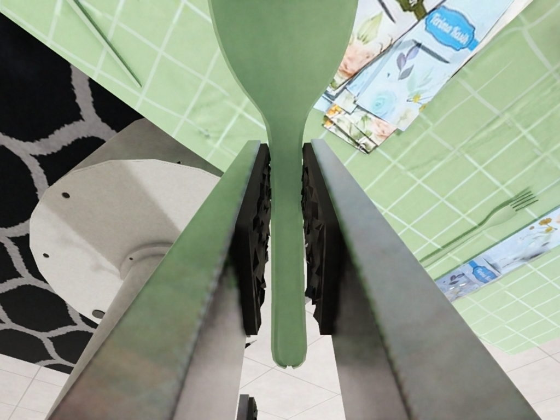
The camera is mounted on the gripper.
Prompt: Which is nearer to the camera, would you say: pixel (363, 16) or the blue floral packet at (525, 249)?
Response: pixel (363, 16)

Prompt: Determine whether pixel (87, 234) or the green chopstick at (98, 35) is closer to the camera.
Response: the green chopstick at (98, 35)

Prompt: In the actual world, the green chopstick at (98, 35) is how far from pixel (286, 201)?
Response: 26.1 centimetres

